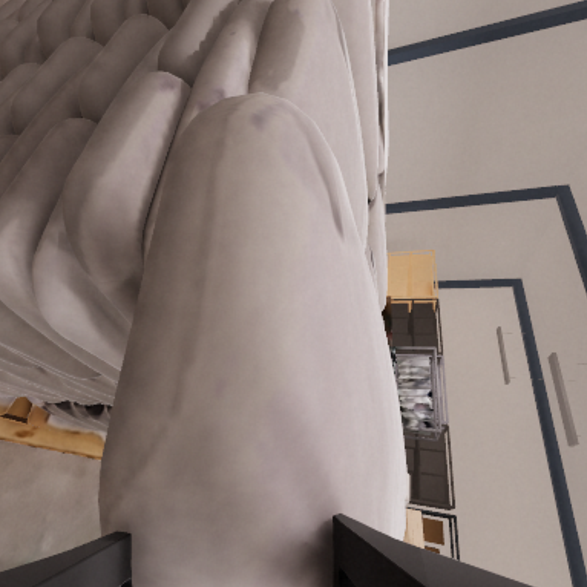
### In terms of distance to the camera, which is greater: the cushion located at (253, 203) or the spot at pixel (247, 431)? Reply in plain English.
The cushion located at (253, 203) is the farther one.

### Not the pixel distance, the real one: how far is the cushion located at (253, 203) from the spot at pixel (17, 198) (centimetres)? Reply in plain English.
roughly 27.1 centimeters

### How much distance lies between the spot at pixel (52, 321) and the spot at pixel (302, 57), point to point (centimetres)? Reply in plain English.
My estimate is 31.0 centimeters.

### I'm trying to figure out if the spot at pixel (275, 121) or the spot at pixel (213, 541) is closer to the camera. Which? Reply in plain English.
Closer: the spot at pixel (213, 541)

### How far does the spot at pixel (275, 121) sit from the spot at pixel (354, 552) (centimetres)? Reply in plain English.
They're about 13.5 centimeters apart.

### Let me know the depth of the spot at pixel (52, 321). In centimetres, please. Reply in plain English.
The depth is 25.1 centimeters.

### The spot at pixel (354, 552) or the spot at pixel (17, 198): which one is farther away from the camera? Reply in plain English.
The spot at pixel (17, 198), it's more distant.

### Find the distance between the spot at pixel (302, 57) and the camera. In centimetres, please. Reply in plain English.
Maybe 32.5 centimeters.

